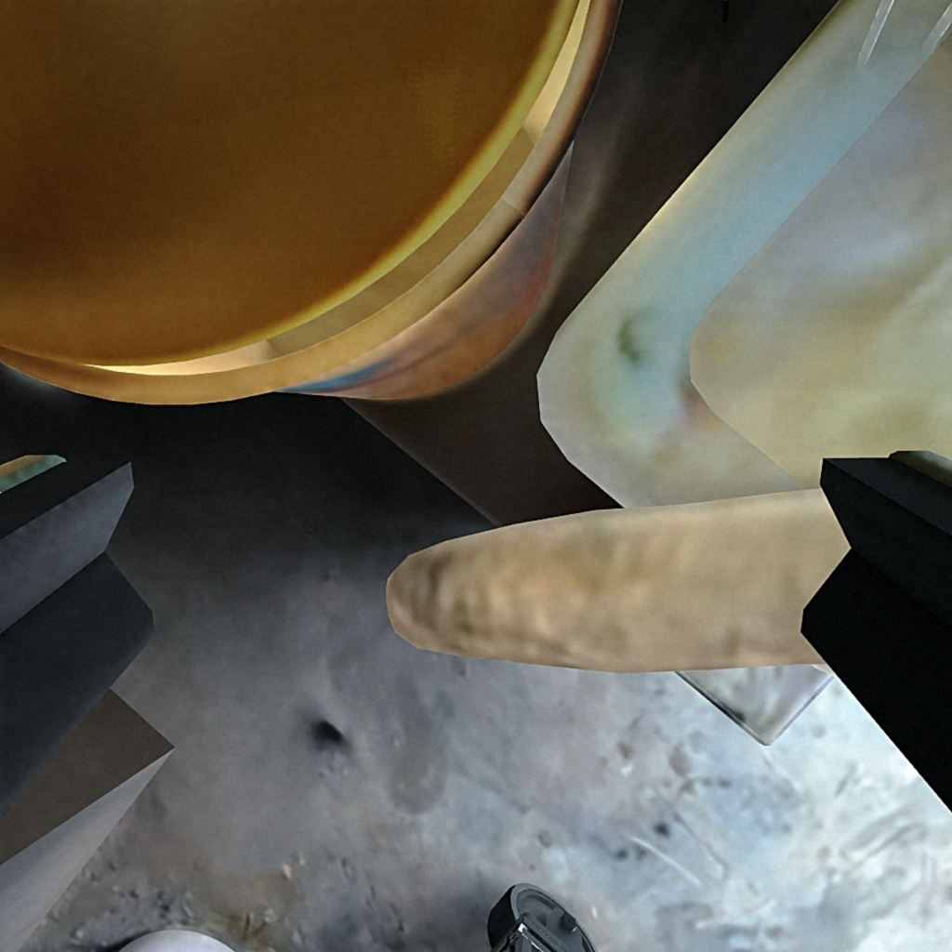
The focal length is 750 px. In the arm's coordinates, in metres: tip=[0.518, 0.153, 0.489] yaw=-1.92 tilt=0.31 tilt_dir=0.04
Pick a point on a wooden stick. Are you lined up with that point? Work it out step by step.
Wooden stick: at (561, 579)
Going straight down, the gripper lands at: (555, 481)
Offset right in the image ≈ 0.009 m
Offset up in the image ≈ -0.027 m
Image right, in the arm's axes = (cos(yaw), sin(yaw)) = (cos(-1.92), sin(-1.92)) = (-0.342, -0.940)
Image up, in the arm's axes = (-sin(yaw), cos(yaw)) = (0.940, -0.342)
Move = offset right × image right + offset up × image up = 0.009 × (-0.342, -0.940) + (-0.027) × (0.940, -0.342) = (-0.028, 0.001) m
Target = tip + move = (0.518, 0.153) + (-0.028, 0.001) = (0.490, 0.154) m
Distance to move = √((-0.028)² + 0.001²) = 0.028 m
Lined up (within 0.02 m)? 0.028 ≥ 0.02, so no
